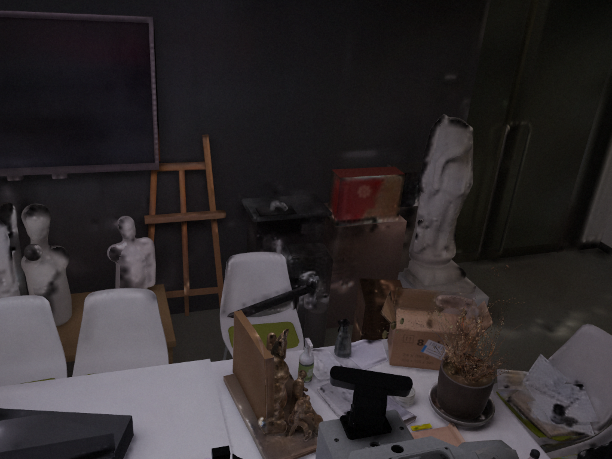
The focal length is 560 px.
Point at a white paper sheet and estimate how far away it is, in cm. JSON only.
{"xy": [362, 351], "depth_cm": 276.0}
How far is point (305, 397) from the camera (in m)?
2.190
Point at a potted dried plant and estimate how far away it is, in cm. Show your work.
Pixel: (464, 390)
Edge pixels: (456, 418), (474, 325)
Size in pixels = √((474 − 456)² + (418 − 325)²) = 95 px
Real size ≈ 40.6 cm
Distance from the camera = focal length × real size / size in pixels = 560 × 40.6 / 95 = 239.3 cm
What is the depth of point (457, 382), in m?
2.295
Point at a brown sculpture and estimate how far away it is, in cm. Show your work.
Pixel: (256, 379)
Edge pixels: (232, 399), (303, 369)
Size in pixels = √((303 − 232)² + (399 − 369)²) = 77 px
Real size ≈ 33.5 cm
Distance from the camera = focal length × real size / size in pixels = 560 × 33.5 / 77 = 243.6 cm
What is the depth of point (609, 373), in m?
2.842
